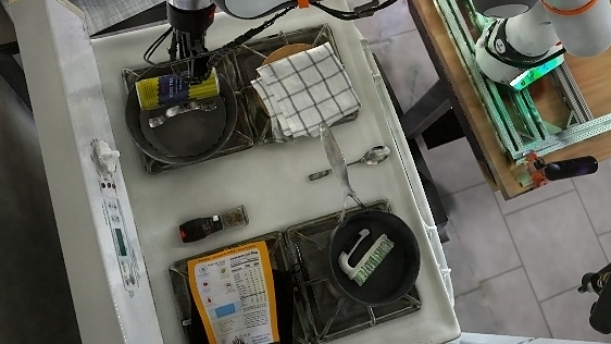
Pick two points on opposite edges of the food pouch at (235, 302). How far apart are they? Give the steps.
True size ≈ 13.5 cm
Endpoints: (199, 312), (274, 293)
Size in the image = √((274 - 199)² + (312 - 293)²) = 77 px
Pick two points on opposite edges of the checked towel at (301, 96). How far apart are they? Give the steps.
True size ≈ 17.4 cm
Endpoints: (267, 109), (349, 78)
Size in the image = √((349 - 267)² + (109 - 78)²) = 88 px
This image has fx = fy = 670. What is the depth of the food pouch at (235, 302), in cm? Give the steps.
Distance from the camera = focal length · true size / size in the image = 670 · 13.5 / 77 = 117.5 cm
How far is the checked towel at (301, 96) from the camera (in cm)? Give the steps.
Distance from the camera = focal length · true size / size in the image = 670 · 17.4 / 88 = 132.5 cm
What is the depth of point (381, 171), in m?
1.350
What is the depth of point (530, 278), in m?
2.275
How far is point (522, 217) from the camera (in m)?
2.337
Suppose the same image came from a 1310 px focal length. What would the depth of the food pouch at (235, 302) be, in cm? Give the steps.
Distance from the camera = focal length · true size / size in the image = 1310 · 13.5 / 77 = 229.7 cm
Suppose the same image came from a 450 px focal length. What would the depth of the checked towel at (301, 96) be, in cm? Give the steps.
Distance from the camera = focal length · true size / size in the image = 450 · 17.4 / 88 = 89.0 cm
